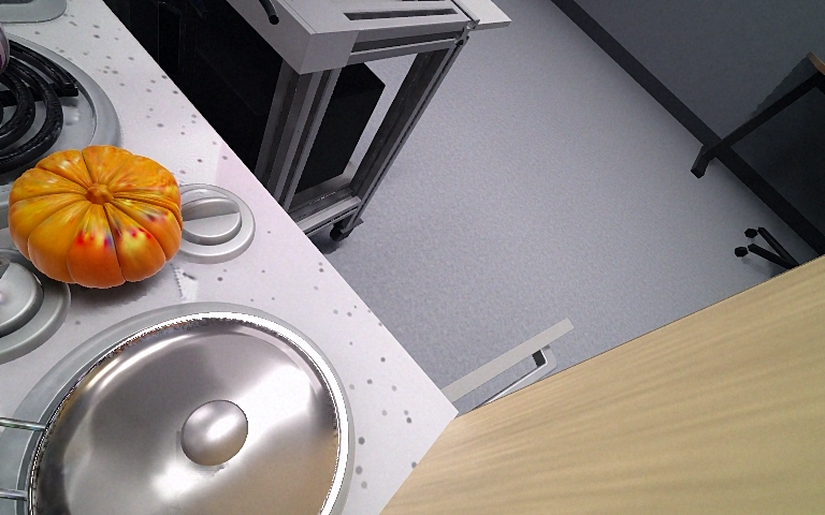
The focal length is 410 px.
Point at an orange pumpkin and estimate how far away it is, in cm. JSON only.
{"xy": [122, 184], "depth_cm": 17.5}
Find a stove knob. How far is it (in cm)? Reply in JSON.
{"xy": [204, 227], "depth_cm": 21.8}
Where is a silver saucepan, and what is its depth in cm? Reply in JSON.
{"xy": [297, 340], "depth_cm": 16.7}
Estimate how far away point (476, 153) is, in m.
1.456
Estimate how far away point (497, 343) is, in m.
1.021
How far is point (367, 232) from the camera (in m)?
1.018
